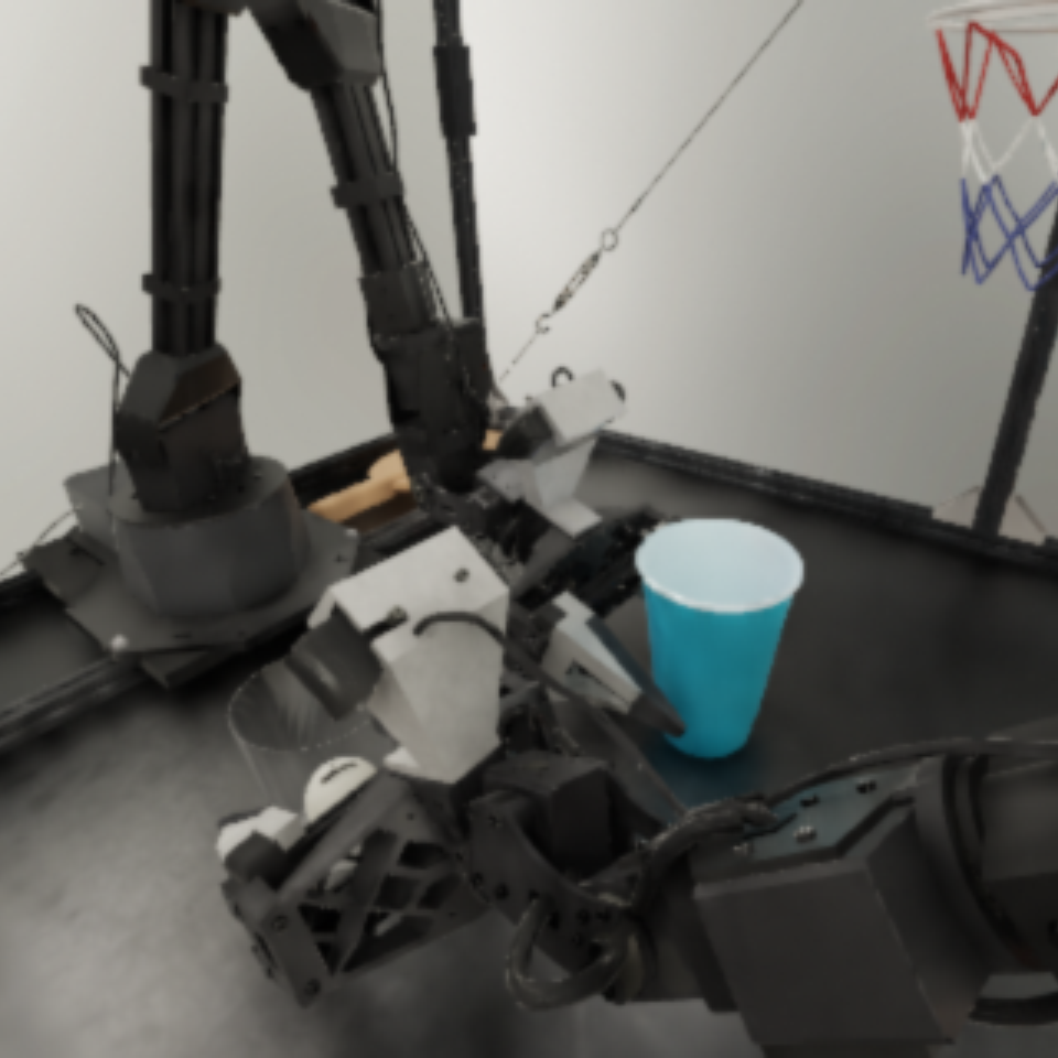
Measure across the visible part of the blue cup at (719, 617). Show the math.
Actual size ≈ 13.6 cm
Edge pixels: (719, 519), (719, 757)
Size in pixels = 757 - 519 = 238 px
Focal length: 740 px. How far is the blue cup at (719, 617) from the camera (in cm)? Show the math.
Depth = focal length * actual size / size in pixels = 740 * 13.6 / 238 = 42.3 cm
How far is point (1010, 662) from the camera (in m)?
0.492
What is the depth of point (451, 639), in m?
0.246
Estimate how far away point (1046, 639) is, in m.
0.512
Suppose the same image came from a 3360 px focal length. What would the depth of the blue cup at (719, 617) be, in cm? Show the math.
Depth = focal length * actual size / size in pixels = 3360 * 13.6 / 238 = 192.0 cm
